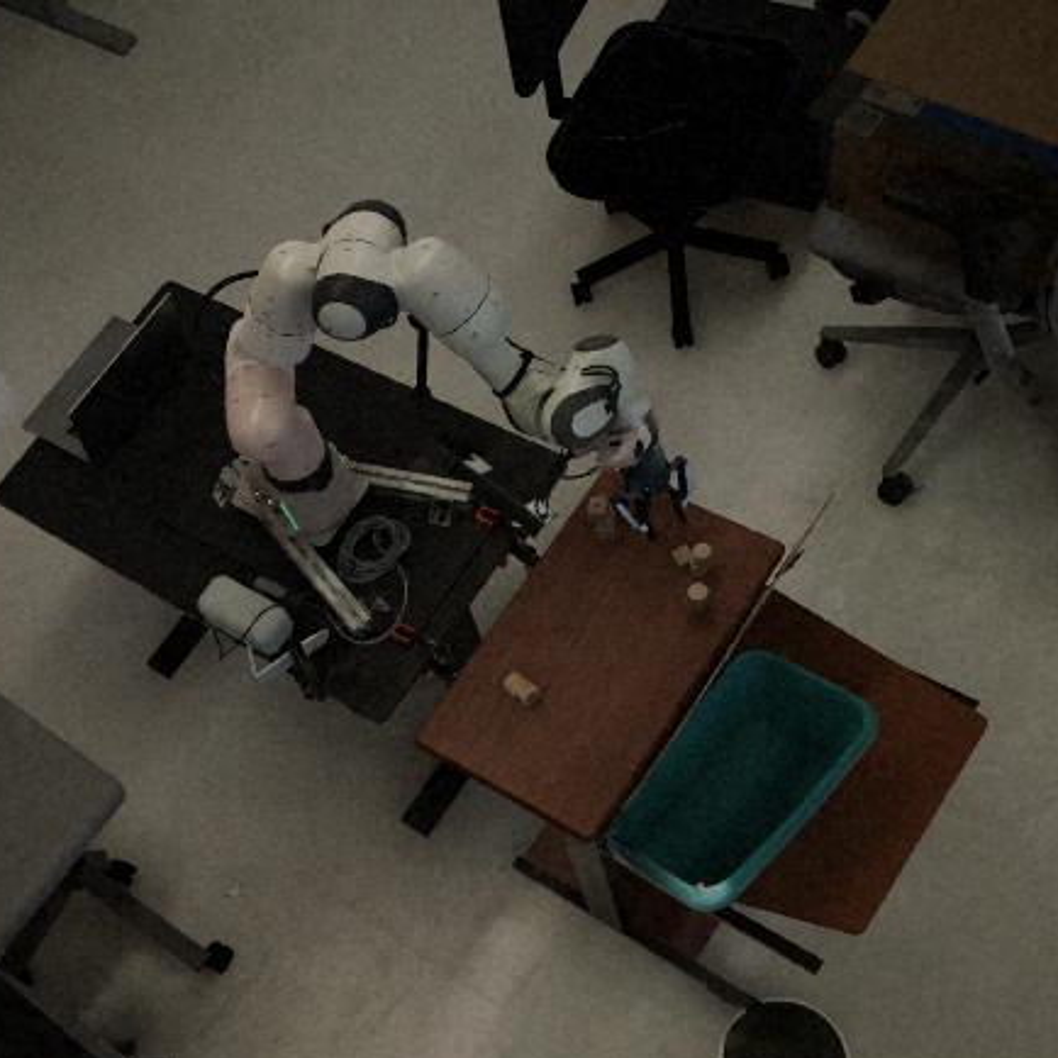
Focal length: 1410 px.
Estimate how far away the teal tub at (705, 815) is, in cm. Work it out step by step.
Real span ~ 41.2 cm
Edge pixels: (656, 884), (821, 677)
Span in the image = sqrt((821 - 656)**2 + (884 - 677)**2) = 265 px
Depth = focal length * real span / span in the image = 1410 * 41.2 / 265 = 219.2 cm
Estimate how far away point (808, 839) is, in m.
2.240
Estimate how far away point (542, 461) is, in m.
2.546
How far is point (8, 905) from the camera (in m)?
2.699
